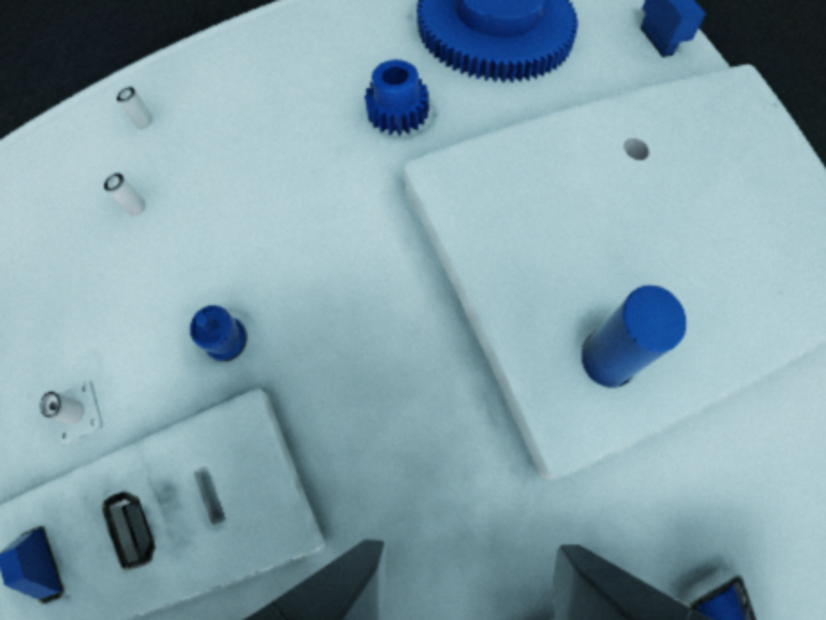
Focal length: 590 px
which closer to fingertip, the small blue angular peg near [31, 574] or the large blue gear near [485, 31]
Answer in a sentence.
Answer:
Of the small blue angular peg near [31, 574] and the large blue gear near [485, 31], the one closer to the gripper's fingertips is the small blue angular peg.
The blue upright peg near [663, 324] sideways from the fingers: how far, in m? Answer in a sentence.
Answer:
The left/right gap between the gripper fingers and the blue upright peg near [663, 324] measures 0.044m to the right.
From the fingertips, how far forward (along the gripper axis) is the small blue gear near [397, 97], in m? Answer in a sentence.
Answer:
The approach depth from the fingertips to the small blue gear near [397, 97] is about 0.095m.
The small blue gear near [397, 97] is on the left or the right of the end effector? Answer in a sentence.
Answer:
The small blue gear near [397, 97] lies to the gripper's left.
